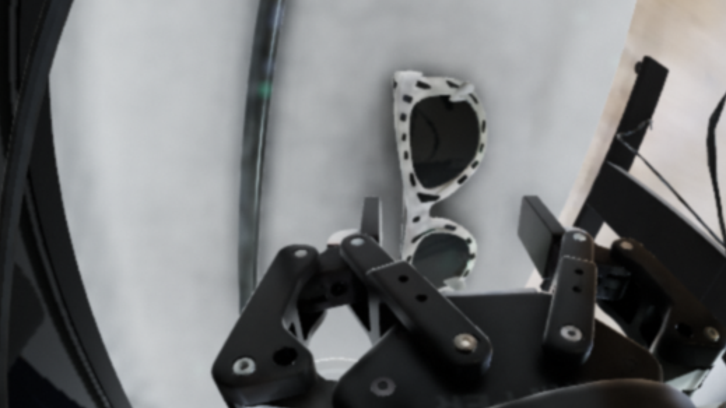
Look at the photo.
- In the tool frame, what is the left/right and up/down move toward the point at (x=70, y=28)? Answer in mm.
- 198 mm left and 106 mm up
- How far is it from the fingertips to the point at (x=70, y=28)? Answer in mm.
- 225 mm
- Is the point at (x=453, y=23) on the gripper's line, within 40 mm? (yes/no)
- No
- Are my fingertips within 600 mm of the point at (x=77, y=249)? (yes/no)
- Yes
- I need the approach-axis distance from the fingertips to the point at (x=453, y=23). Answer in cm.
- 1.1 cm
